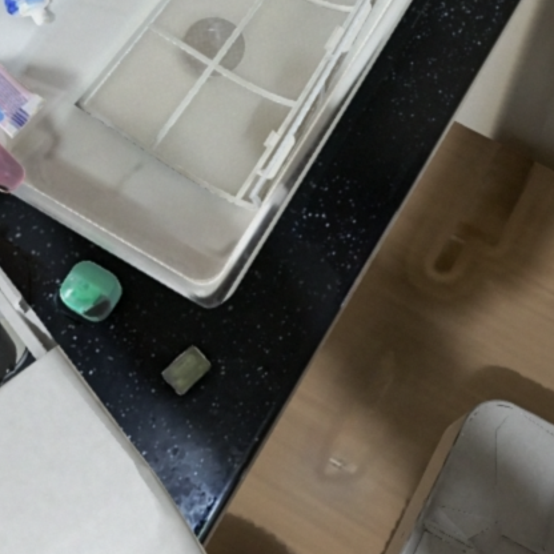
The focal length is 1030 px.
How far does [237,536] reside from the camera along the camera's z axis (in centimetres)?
156.0

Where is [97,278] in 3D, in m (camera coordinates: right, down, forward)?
(-0.141, 0.002, 0.806)

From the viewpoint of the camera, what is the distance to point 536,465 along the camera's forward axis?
1.33 m

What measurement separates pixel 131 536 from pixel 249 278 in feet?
1.55

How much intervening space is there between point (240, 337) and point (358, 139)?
0.20 meters

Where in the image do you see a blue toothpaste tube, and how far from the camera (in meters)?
(32, 5), 0.727 meters

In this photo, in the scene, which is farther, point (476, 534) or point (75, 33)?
point (476, 534)

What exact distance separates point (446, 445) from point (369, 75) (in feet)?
2.22

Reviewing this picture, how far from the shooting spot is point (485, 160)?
1.71 metres

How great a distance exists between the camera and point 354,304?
1.65 m

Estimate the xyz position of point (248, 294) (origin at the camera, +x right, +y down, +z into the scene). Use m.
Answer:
(-0.023, 0.014, 0.829)

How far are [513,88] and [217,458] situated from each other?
3.072 ft

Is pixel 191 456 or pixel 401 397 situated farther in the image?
pixel 401 397

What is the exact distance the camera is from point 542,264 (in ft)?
5.46

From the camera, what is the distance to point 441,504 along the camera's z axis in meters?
1.32

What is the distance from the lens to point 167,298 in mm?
829

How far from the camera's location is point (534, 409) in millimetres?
1606

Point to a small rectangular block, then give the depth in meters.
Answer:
(188, 376), 0.803 meters

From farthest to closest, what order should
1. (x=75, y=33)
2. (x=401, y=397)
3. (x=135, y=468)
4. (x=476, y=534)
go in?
(x=401, y=397) → (x=476, y=534) → (x=75, y=33) → (x=135, y=468)
